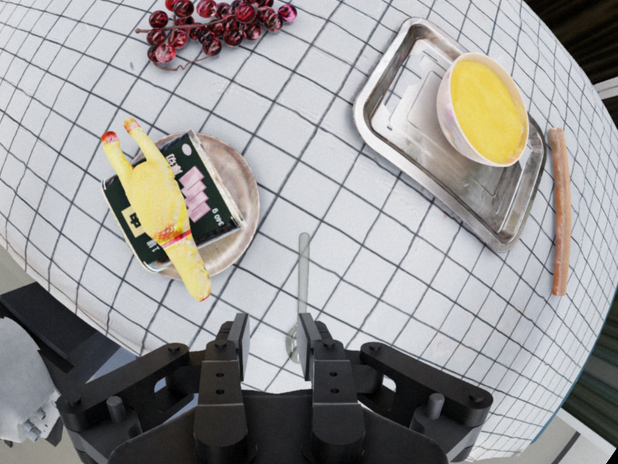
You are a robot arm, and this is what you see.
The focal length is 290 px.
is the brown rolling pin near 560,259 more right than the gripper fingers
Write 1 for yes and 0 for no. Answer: 1
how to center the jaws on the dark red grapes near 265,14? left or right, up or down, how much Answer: 0.6 centimeters to the left, then 25.8 centimeters up.
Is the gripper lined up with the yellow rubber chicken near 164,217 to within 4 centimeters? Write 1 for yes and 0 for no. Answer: 0
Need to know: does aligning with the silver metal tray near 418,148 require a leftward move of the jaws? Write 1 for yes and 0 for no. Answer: 0
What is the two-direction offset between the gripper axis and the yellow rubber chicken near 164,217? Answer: 7.3 centimeters to the left, then 6.1 centimeters up.
